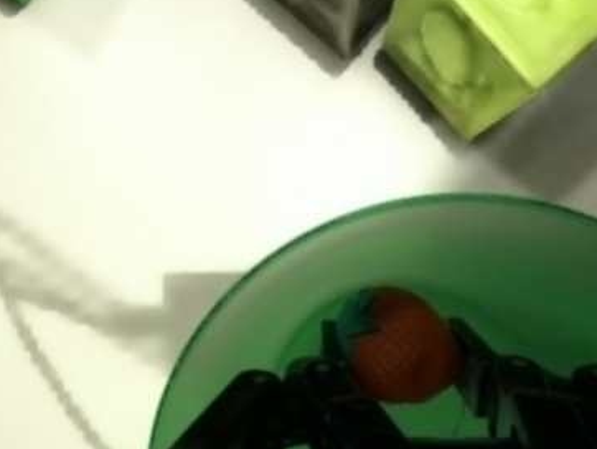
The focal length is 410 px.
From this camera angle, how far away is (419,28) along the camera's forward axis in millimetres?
154

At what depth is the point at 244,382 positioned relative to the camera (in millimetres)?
109

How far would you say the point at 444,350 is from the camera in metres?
0.135

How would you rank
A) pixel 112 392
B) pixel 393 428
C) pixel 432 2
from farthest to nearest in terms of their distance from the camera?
pixel 112 392 > pixel 432 2 > pixel 393 428

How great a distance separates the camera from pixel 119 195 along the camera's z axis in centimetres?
18.2

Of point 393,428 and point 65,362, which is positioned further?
point 65,362

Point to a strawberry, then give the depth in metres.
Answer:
(371,337), 0.132 metres

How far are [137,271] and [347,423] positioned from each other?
129 mm

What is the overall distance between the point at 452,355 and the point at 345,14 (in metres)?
0.122

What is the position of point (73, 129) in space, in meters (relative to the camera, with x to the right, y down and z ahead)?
(-0.101, -0.040, 0.184)

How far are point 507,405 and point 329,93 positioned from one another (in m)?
0.134

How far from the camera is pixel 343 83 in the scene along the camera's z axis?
0.595ft

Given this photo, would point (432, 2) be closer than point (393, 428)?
No

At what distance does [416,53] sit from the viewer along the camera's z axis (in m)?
0.164

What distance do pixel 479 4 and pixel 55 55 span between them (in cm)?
16.9

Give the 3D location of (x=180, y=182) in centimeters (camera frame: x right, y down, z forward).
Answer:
(-5.2, -1.6, 18.1)

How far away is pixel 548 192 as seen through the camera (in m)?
0.176

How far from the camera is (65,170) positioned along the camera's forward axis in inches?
7.21

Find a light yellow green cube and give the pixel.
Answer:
[460,4]
